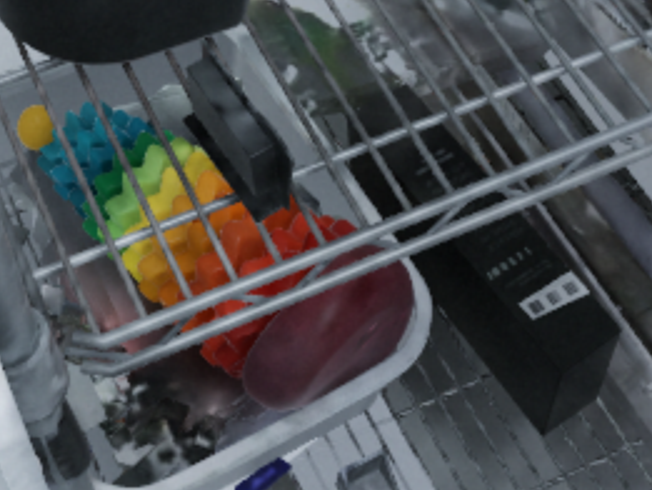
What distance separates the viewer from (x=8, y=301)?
51.1 centimetres

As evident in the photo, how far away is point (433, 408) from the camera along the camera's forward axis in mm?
1352

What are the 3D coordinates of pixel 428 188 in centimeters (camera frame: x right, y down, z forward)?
(8.3, -4.6, 114.7)

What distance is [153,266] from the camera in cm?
103.4

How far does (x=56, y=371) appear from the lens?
1.867ft

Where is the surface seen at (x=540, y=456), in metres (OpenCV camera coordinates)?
(0.197, 0.194, 1.329)

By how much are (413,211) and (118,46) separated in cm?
14.9

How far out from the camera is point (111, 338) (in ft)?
1.830

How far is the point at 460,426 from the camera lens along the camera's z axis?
1.343 m

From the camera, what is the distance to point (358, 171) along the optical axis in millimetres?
1230

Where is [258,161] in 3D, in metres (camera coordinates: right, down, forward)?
(-0.027, -0.033, 0.556)

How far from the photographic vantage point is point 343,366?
1025 mm

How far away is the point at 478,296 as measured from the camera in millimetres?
1138
